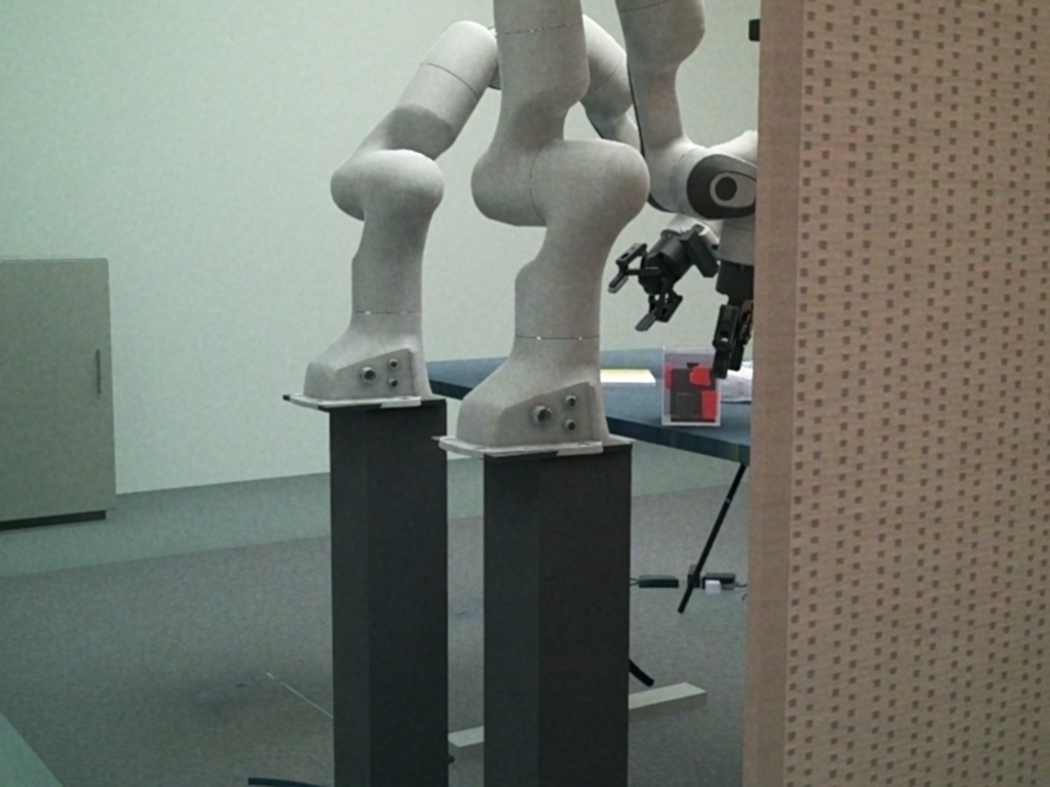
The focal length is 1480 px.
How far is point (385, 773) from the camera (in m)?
2.344
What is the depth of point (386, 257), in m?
2.261
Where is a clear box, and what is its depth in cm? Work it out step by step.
Location: (680, 379)
Edges: (691, 345), (691, 425)
Apparent size = 425 - 345 = 80 px
Physical size: about 11.9 cm
Distance from the camera = focal length * physical size / apparent size = 1480 * 11.9 / 80 = 220.2 cm
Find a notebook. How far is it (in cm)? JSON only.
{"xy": [646, 376], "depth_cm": 257.7}
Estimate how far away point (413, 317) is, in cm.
230.1
